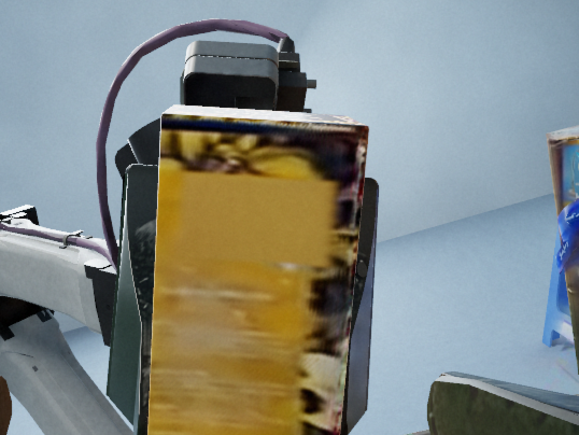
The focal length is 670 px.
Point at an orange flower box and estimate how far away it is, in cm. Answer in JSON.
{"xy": [267, 269], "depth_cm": 16.4}
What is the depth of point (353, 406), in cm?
25.9
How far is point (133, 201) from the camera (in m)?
0.285
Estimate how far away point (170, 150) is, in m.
0.160
